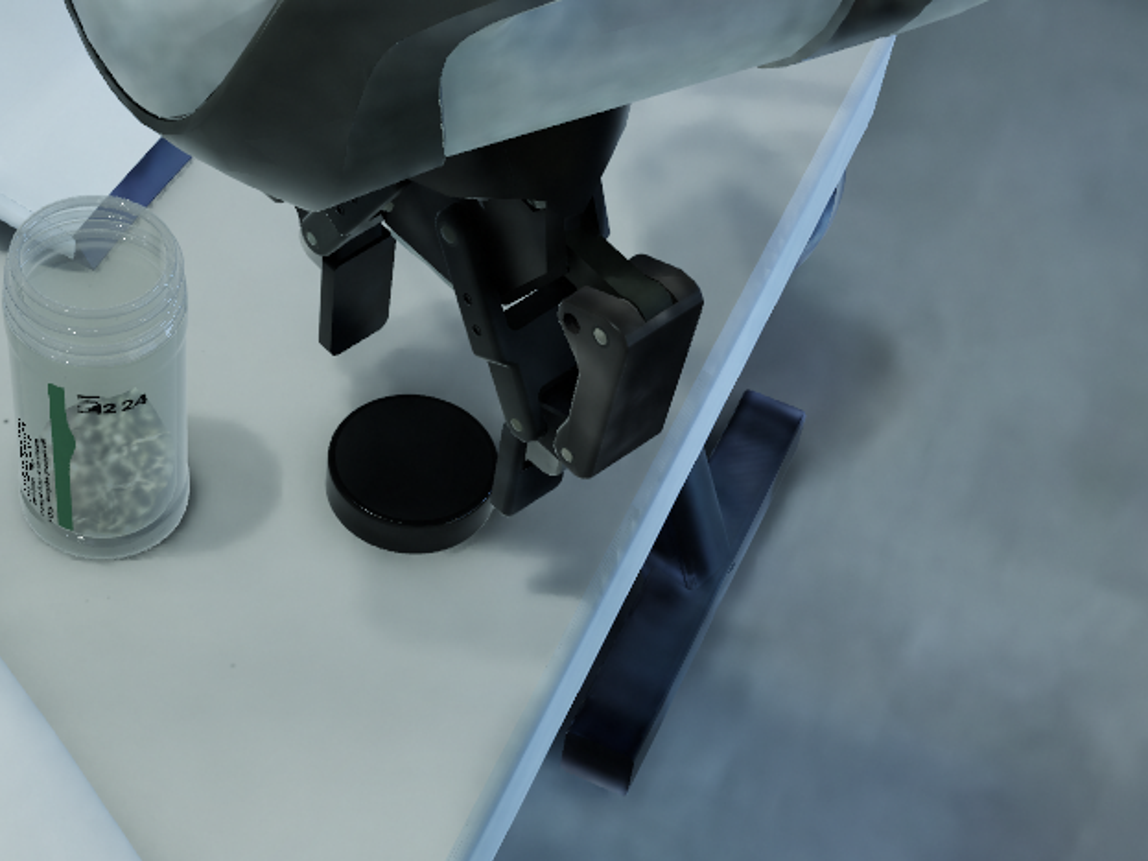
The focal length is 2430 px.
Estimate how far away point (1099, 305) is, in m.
1.995
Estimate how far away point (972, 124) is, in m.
2.115
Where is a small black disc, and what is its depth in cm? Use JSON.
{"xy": [384, 474], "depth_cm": 69.4}
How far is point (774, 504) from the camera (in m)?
1.835
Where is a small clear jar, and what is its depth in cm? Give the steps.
Position in the image: (65, 323)
Endpoints: (11, 377), (185, 376)
Apparent size = sqrt((185 - 11)^2 + (377 - 376)^2) = 174 px
Physical size: about 4.6 cm
Distance = focal length * physical size / apparent size = 2430 * 4.6 / 174 = 64.2 cm
